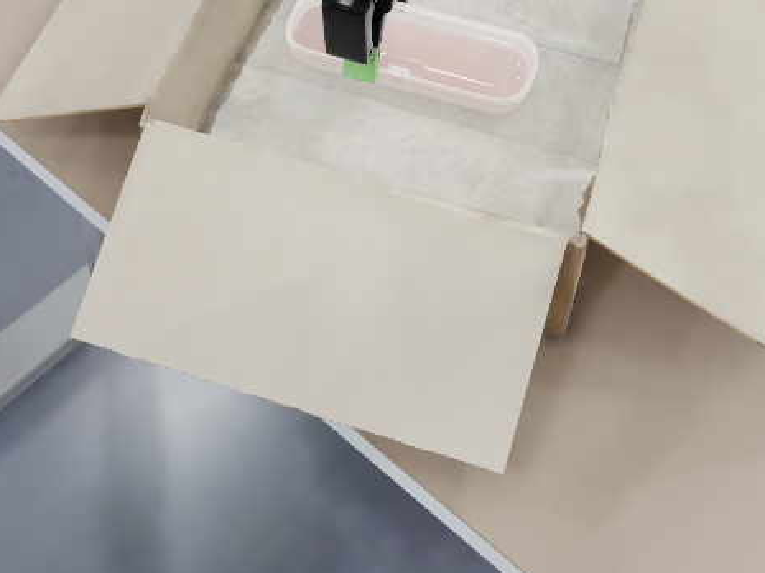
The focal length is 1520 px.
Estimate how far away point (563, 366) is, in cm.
87.2
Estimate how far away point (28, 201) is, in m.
2.045
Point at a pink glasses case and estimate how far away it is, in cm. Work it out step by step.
Location: (510, 58)
Endpoints: (446, 101), (467, 19)
Apparent size = √((467 − 446)² + (101 − 19)²) = 85 px
Physical size ≈ 5.7 cm
Depth = focal length × physical size ÷ apparent size = 1520 × 5.7 ÷ 85 = 101.9 cm
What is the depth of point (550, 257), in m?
0.806
